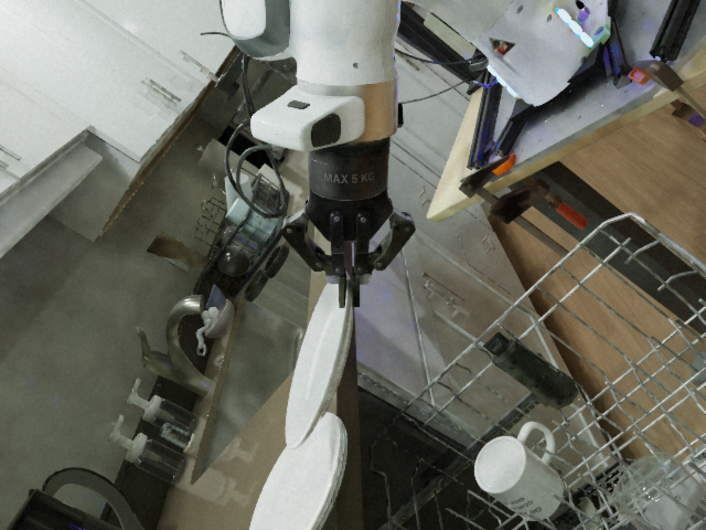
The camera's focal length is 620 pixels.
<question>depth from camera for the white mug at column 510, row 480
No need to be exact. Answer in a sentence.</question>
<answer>The camera sees the white mug at column 510, row 480 at a depth of 3 ft.</answer>
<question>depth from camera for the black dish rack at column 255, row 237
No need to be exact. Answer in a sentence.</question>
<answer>The camera sees the black dish rack at column 255, row 237 at a depth of 6 ft.</answer>
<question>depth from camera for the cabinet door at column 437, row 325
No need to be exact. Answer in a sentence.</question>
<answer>The camera sees the cabinet door at column 437, row 325 at a depth of 4 ft.</answer>
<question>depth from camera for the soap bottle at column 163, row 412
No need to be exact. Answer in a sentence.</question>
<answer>The camera sees the soap bottle at column 163, row 412 at a depth of 5 ft.</answer>
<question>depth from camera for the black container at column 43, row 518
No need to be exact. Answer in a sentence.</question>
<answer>The camera sees the black container at column 43, row 518 at a depth of 3 ft.</answer>
